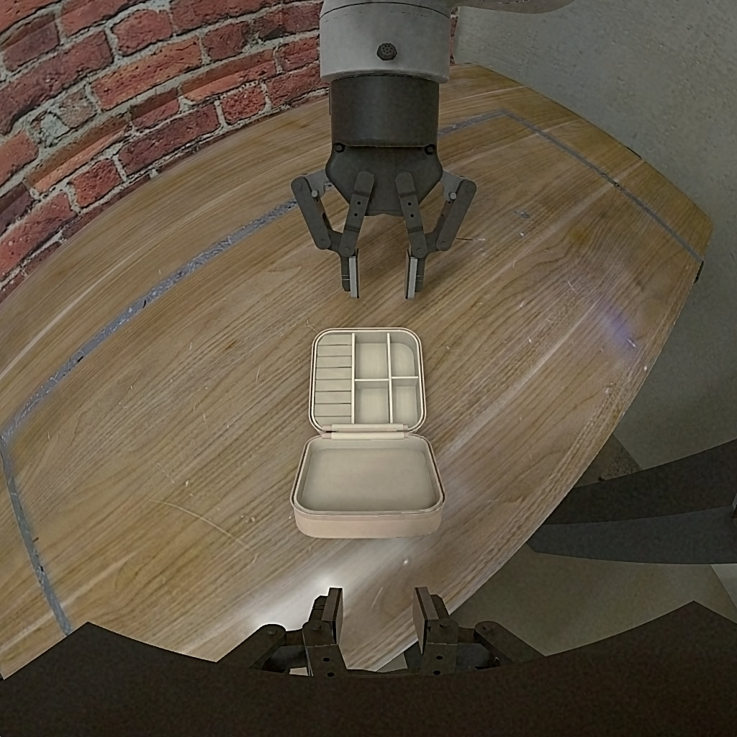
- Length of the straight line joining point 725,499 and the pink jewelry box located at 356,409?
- 510mm
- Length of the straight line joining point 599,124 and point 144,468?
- 1050mm
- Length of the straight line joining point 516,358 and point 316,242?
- 228mm
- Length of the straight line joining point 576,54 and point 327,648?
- 1017mm
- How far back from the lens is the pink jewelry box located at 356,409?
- 327mm
